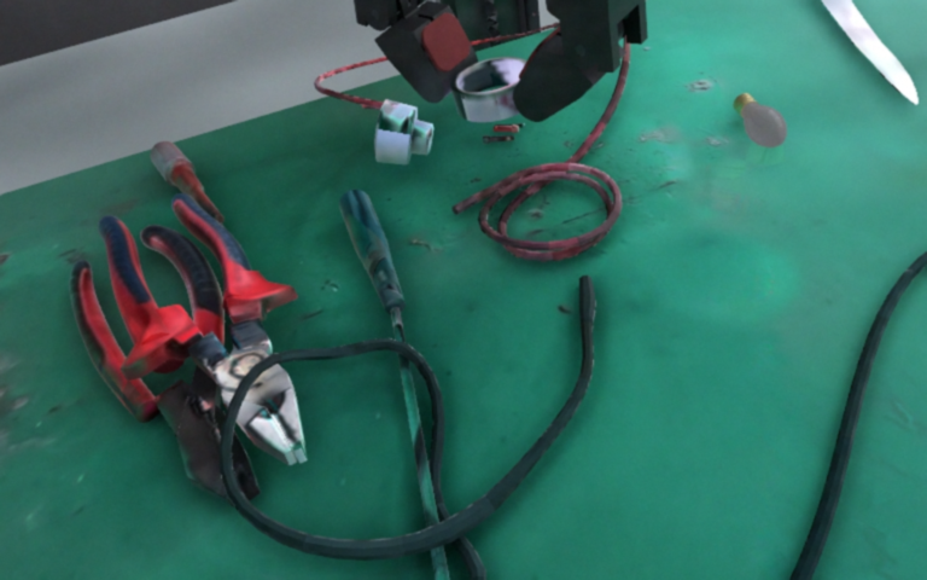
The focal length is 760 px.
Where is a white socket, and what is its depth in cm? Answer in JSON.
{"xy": [403, 143], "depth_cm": 45.9}
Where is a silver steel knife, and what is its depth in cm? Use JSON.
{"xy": [849, 17], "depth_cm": 52.5}
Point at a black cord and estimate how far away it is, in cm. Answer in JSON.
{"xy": [363, 547], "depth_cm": 27.8}
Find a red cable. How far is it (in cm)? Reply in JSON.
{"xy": [517, 247], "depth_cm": 39.7}
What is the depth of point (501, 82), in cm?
49.3
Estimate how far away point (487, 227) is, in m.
0.411
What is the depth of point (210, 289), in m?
0.403
